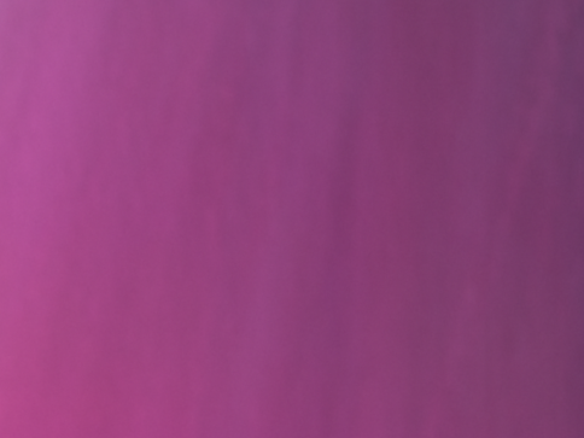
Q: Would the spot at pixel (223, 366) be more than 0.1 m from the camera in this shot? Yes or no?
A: No.
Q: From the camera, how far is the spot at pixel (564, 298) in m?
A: 0.084
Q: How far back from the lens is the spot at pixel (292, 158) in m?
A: 0.089
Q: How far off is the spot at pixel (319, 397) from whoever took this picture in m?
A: 0.081
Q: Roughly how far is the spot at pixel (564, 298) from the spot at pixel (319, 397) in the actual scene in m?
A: 0.016
